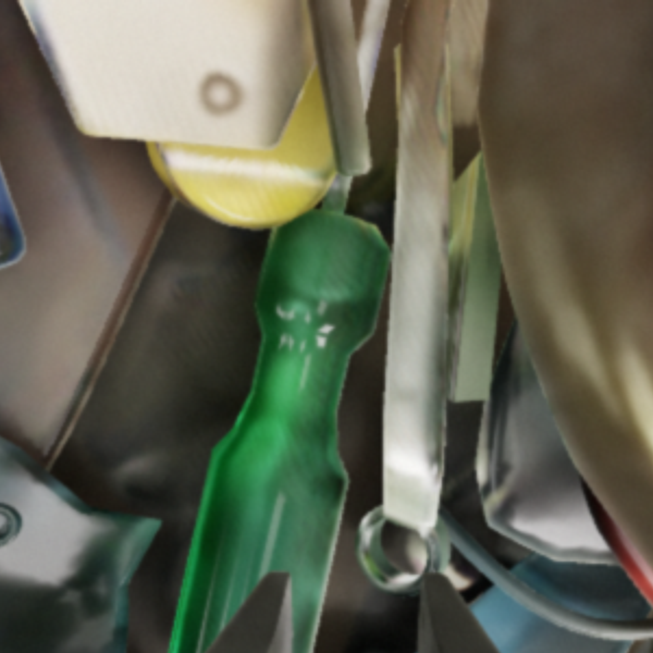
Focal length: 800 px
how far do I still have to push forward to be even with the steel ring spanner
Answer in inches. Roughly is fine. Approx. 3 in
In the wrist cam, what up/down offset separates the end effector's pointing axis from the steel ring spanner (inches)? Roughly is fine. Up by 2 in
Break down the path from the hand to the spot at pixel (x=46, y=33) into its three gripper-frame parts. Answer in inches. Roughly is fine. Left by 2 in; up by 3 in; forward by 2 in
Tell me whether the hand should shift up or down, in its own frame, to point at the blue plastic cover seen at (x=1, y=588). Down
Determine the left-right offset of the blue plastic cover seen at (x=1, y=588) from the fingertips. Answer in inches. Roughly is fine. Left by 3 in
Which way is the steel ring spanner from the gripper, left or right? Right
